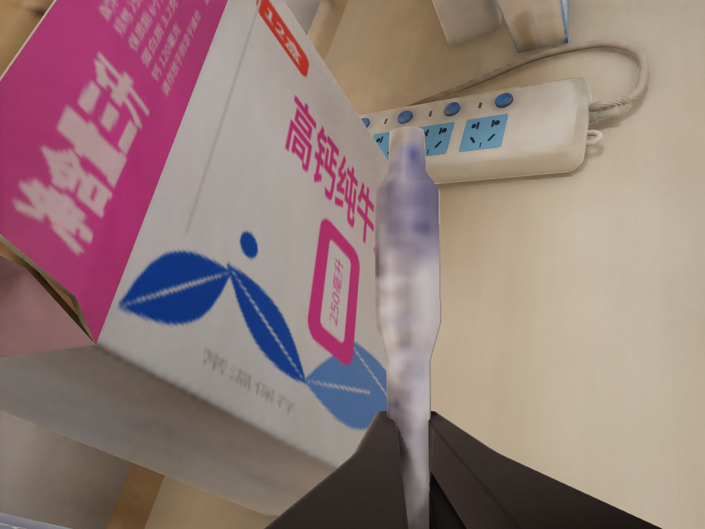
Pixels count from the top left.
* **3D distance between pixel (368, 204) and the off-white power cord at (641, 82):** 217 millimeters.
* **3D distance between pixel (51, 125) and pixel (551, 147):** 311 millimeters.
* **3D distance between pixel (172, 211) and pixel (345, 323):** 120 millimeters.
